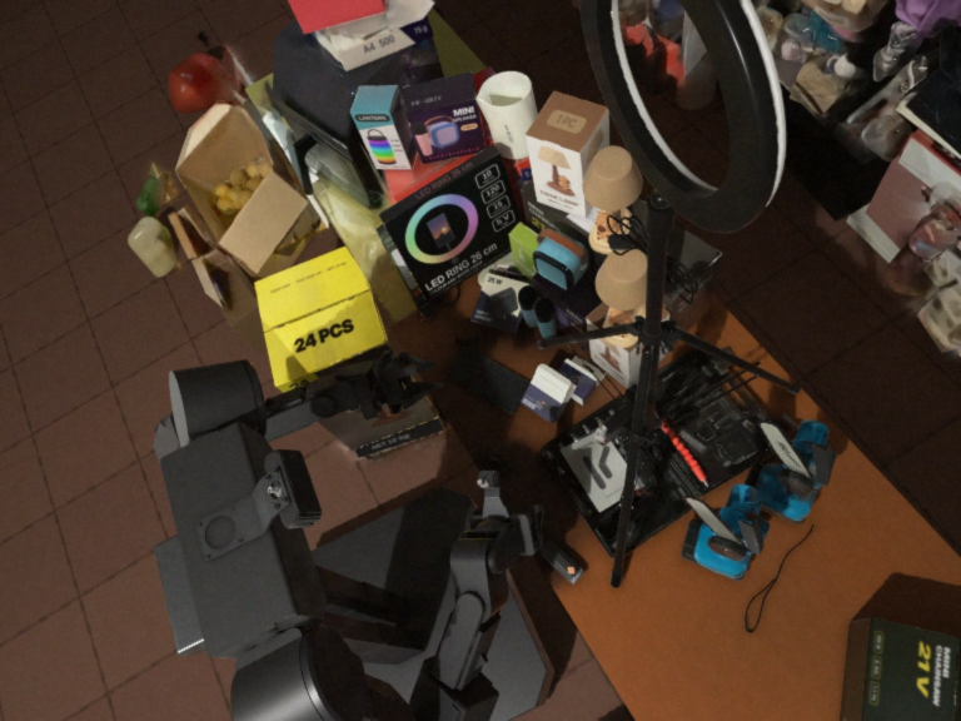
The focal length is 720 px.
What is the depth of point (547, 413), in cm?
137.8
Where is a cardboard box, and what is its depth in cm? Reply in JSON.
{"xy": [274, 222], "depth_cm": 242.0}
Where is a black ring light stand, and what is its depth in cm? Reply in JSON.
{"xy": [743, 203], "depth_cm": 53.7}
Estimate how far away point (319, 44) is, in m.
1.584
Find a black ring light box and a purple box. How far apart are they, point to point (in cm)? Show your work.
Black ring light box: at (452, 239), depth: about 144.6 cm
Purple box: at (452, 128), depth: about 139.1 cm
Gap in the image plane: about 20.5 cm
Depth gap = 144.6 - 139.1 = 5.5 cm
Total distance = sqrt(gap in the image plane^2 + depth gap^2) = sqrt(20.5^2 + 5.5^2) = 21.2 cm
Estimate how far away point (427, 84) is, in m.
1.368
